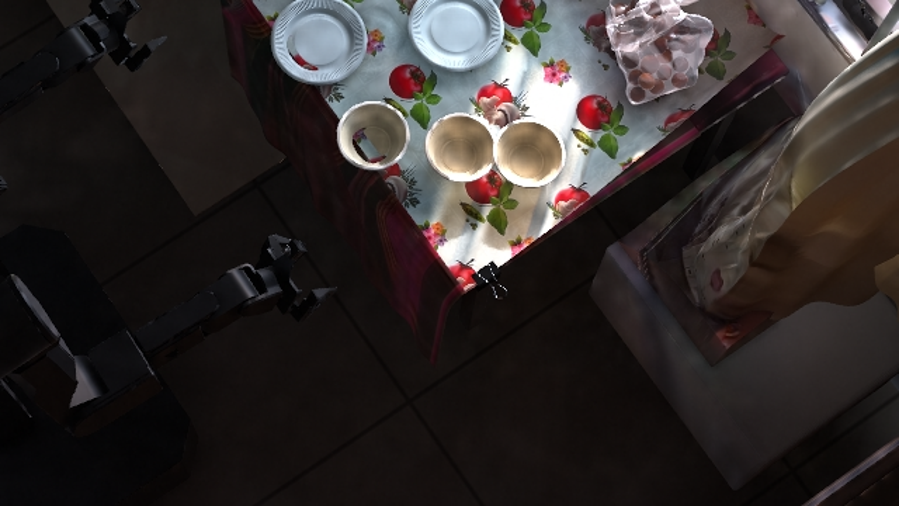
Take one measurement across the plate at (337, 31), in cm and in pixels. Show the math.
Actual span: about 18.1 cm
Edge pixels: (271, 42), (366, 42)
Apparent span = 366 - 271 = 95 px
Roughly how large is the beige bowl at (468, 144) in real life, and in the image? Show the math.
Actual span: about 13.2 cm
Edge pixels: (424, 148), (493, 148)
Apparent span = 493 - 424 = 69 px
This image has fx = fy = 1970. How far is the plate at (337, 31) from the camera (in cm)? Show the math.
Distance from the camera = focal length * actual span / apparent span = 1970 * 18.1 / 95 = 375.3 cm
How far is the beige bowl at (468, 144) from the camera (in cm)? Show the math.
Distance from the camera = focal length * actual span / apparent span = 1970 * 13.2 / 69 = 376.9 cm
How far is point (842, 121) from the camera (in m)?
3.15
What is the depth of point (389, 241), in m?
3.81
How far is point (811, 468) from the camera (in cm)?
430.6
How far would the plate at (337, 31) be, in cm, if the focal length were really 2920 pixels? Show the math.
Distance from the camera = focal length * actual span / apparent span = 2920 * 18.1 / 95 = 556.3 cm
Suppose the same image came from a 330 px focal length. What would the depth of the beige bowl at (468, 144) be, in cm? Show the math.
Distance from the camera = focal length * actual span / apparent span = 330 * 13.2 / 69 = 63.1 cm
